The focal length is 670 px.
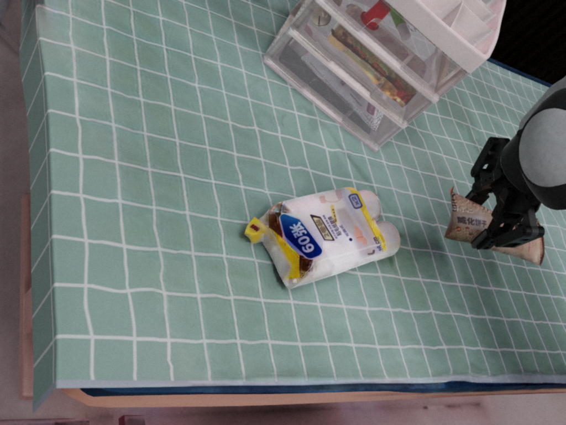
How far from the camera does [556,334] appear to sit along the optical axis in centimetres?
104.4

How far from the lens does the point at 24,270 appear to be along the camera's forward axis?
1.345 metres

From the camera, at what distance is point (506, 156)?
728 millimetres

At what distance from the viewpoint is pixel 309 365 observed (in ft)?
2.357

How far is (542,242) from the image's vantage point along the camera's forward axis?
2.977ft

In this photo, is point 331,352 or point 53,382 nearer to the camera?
point 53,382

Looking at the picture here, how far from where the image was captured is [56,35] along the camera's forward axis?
0.739 metres

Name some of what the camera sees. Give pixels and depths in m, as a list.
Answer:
- brown snack packet (462, 211): 0.818 m

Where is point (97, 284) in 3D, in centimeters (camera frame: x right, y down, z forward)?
(-17.1, 6.6, 61.7)

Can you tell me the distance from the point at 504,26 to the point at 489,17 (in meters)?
0.722

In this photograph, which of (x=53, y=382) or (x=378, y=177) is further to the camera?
(x=378, y=177)

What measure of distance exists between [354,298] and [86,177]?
1.136 ft

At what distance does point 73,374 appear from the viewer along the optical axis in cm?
56.1

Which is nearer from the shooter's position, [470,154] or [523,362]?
[523,362]

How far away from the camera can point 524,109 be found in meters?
1.419

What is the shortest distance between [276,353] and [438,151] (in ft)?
1.793

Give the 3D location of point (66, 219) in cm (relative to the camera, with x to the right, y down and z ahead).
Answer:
(-20.4, 0.7, 63.1)

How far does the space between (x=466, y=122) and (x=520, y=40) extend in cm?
52.0
